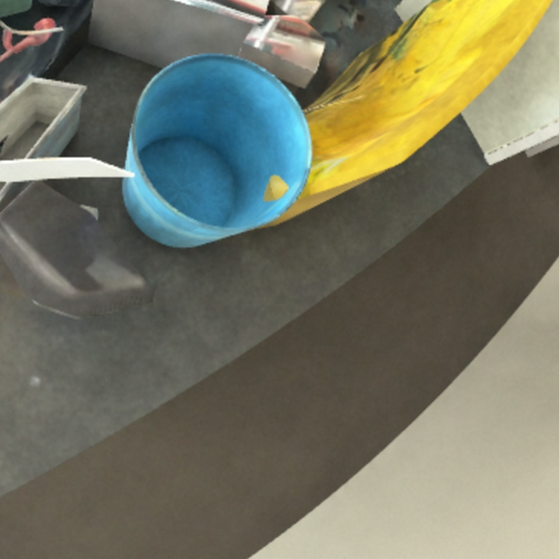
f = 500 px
| camera proximity the yellow plastic sack at (x=491, y=12) vs point (x=83, y=460) | the yellow plastic sack at (x=491, y=12) |
| camera depth of point (x=83, y=487) | 1298 mm |
| the blue plastic container at (x=258, y=127) ↔ the yellow plastic sack at (x=491, y=12) distance | 219 mm |
| the silver box at (x=162, y=2) distance from lens | 324 mm |
| the blue plastic container at (x=258, y=127) depth from viewpoint | 358 mm |
| point (x=188, y=45) depth (from camera) | 373 mm |
